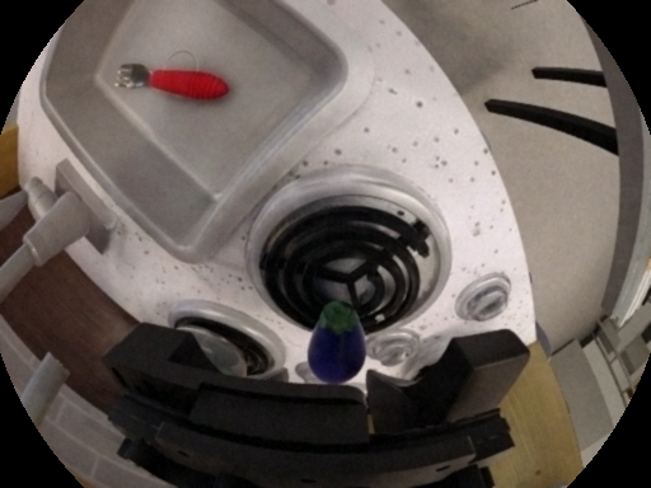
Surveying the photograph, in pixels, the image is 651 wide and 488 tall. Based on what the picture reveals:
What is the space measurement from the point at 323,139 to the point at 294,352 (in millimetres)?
201

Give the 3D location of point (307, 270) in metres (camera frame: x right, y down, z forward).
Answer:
(-0.010, 0.015, 0.133)

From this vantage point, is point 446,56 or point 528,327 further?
point 446,56

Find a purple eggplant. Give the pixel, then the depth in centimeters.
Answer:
[336, 337], 11.9 centimeters

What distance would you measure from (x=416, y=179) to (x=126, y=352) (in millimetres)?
137

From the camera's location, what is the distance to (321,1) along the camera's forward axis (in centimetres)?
6.8

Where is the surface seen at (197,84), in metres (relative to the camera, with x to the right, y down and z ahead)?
(-0.096, -0.120, 0.131)

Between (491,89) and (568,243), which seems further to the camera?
(568,243)

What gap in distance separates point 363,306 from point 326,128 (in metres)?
0.111

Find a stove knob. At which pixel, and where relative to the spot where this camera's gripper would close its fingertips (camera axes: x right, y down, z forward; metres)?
(388,350), offset (0.055, 0.007, 0.048)

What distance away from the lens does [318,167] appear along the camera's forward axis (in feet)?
0.384

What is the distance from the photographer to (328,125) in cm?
10.2

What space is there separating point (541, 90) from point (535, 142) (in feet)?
0.668

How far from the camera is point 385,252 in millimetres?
131

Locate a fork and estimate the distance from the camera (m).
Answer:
[179, 87], 0.130 m

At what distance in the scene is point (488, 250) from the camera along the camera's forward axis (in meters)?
0.139

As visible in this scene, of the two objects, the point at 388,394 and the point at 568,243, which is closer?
the point at 388,394

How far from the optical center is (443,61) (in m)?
0.486

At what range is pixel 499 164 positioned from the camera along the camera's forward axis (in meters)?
0.642

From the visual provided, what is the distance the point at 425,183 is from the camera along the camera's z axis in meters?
0.118
